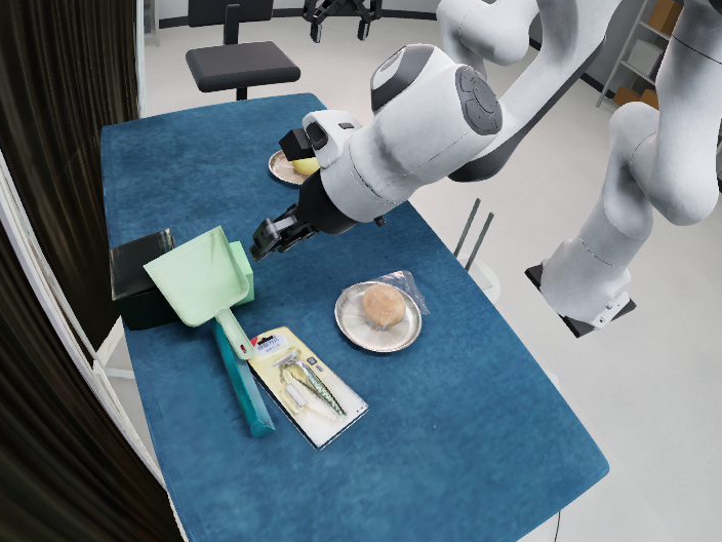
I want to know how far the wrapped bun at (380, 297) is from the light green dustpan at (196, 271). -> 27.9 centimeters.
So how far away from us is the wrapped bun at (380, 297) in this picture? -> 71.0 centimeters.
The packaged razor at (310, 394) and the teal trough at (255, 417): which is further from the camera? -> The packaged razor.
